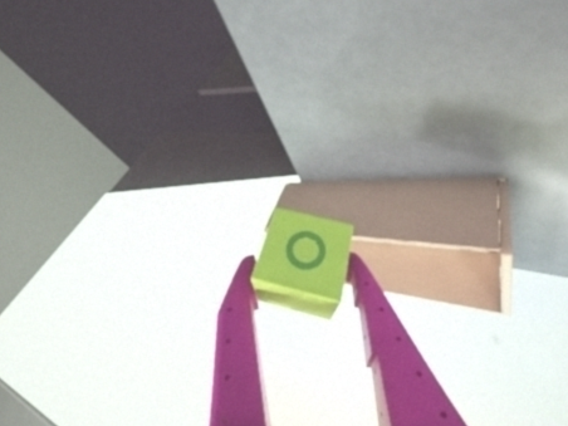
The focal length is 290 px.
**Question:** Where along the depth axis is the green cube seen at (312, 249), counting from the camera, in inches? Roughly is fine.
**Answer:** 4 in

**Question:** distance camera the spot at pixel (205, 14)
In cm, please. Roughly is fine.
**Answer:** 96 cm

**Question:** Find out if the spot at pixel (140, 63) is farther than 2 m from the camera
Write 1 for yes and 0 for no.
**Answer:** 0

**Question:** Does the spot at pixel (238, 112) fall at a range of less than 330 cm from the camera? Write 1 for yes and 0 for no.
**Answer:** 1

